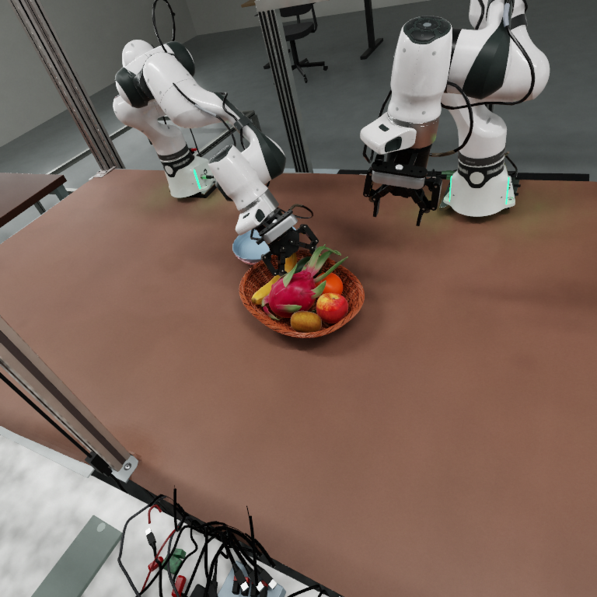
The red apple at (330, 302) appears at a camera distance of 0.998 metres.
Looking at the pink dragon fruit at (303, 289) and point (377, 146), what sits nearer the lens is point (377, 146).
The distance separating the red apple at (330, 302) and the pink dragon fruit at (303, 289) is roughly 0.070 metres.
Along the camera's viewing axis, point (520, 511) is 0.685 metres out.
